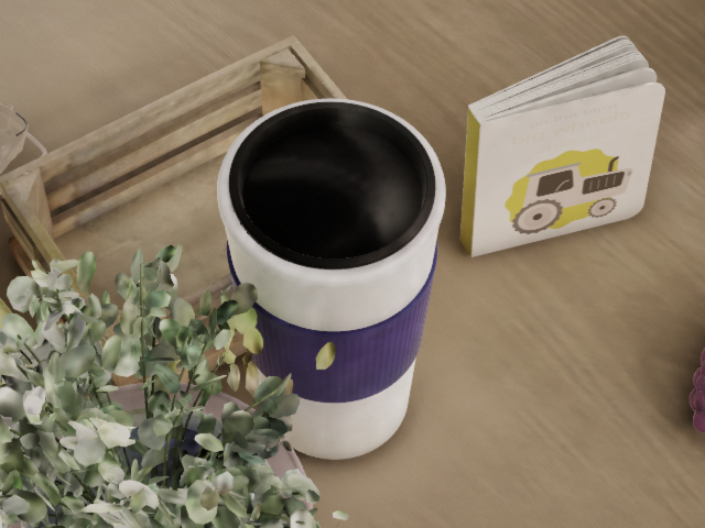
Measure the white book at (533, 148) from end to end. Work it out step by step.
Physical size: about 9.3 cm
Endpoints: (464, 166), (659, 118)
Apparent size = sqrt((659 - 464)^2 + (166 - 118)^2) = 201 px
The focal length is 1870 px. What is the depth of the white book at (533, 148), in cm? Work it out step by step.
Distance = focal length * physical size / apparent size = 1870 * 9.3 / 201 = 86.5 cm
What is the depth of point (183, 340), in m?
0.687
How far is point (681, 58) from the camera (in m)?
0.983
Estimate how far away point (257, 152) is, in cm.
74.5
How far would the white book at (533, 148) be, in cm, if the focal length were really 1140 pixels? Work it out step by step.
Distance = focal length * physical size / apparent size = 1140 * 9.3 / 201 = 52.7 cm
